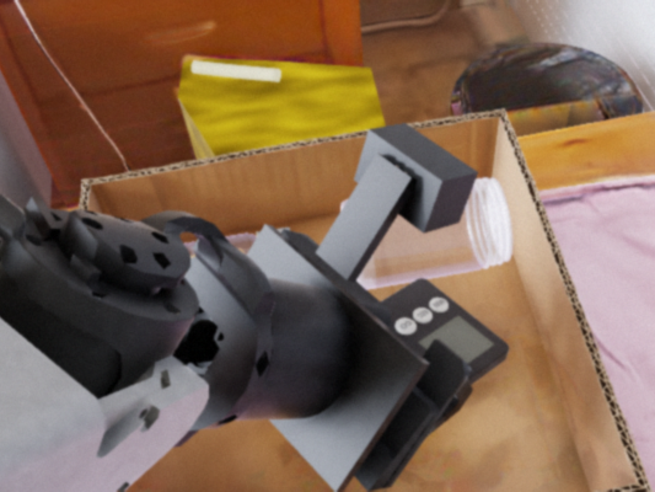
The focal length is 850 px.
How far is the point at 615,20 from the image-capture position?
1.129 meters

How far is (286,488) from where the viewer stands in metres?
0.426

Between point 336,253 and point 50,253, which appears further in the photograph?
point 336,253

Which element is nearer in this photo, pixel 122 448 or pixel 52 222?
pixel 122 448

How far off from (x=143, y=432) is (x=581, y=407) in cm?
24.9

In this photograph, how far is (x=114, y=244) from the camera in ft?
0.803

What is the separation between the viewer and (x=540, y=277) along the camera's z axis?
455 millimetres

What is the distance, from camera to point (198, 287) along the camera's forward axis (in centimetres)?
31.2

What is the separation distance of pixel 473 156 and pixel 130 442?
0.343m

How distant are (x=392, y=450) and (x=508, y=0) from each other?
4.351 feet

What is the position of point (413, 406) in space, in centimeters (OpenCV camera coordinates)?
(3.6, 6.7, 35.2)

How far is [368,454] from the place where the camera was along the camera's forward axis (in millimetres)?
342

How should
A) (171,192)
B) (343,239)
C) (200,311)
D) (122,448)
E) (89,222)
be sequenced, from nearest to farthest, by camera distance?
(122,448)
(89,222)
(200,311)
(343,239)
(171,192)

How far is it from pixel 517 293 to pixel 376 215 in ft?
0.608

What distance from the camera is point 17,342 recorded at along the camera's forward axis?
20.5 centimetres

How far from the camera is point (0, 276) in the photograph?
9.65 inches

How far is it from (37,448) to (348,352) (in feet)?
0.572

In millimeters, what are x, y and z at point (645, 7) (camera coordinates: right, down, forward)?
(391, -292, 1037)

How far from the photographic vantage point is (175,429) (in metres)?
0.253

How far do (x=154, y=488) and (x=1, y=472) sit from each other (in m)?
0.271

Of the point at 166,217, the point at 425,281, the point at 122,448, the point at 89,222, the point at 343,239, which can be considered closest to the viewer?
the point at 122,448

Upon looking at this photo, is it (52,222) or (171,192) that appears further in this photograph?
(171,192)

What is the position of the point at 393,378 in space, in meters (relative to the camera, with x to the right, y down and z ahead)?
(0.026, 0.052, 0.334)
